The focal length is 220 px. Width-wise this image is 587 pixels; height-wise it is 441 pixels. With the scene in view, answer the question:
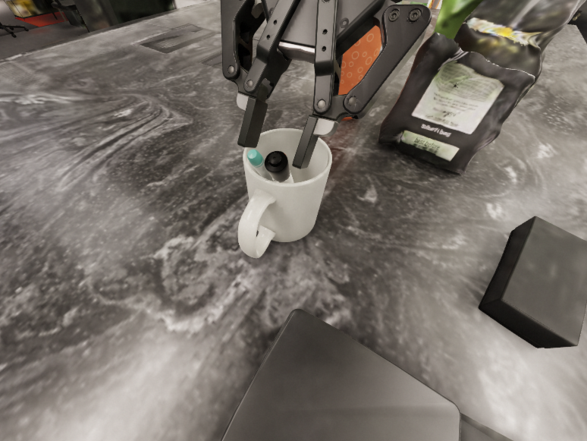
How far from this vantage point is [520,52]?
0.314 m

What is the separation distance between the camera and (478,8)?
324 mm

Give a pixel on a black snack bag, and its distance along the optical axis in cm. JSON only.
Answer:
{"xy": [455, 83], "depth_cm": 30.7}

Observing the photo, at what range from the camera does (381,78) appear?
0.425 feet

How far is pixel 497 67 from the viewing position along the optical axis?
28.5 centimetres

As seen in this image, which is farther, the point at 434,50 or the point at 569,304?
the point at 434,50

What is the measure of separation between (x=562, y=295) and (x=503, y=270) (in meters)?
0.038

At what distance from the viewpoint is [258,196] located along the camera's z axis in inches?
7.32

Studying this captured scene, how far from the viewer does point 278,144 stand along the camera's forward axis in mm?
235

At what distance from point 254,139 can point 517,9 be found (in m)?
0.409

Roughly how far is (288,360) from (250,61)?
0.233 metres

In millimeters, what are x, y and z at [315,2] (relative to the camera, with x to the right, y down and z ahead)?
(12, -134, 129)

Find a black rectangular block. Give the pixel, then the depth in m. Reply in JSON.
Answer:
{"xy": [537, 308], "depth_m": 0.214}

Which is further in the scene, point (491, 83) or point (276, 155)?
point (491, 83)

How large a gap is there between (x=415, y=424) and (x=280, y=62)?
26.3 centimetres

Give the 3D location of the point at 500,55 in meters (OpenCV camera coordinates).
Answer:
(0.273, -0.227, 0.319)

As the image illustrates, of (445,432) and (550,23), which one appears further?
(550,23)

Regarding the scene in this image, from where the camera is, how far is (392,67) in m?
0.127

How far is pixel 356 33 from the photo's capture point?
0.134 metres
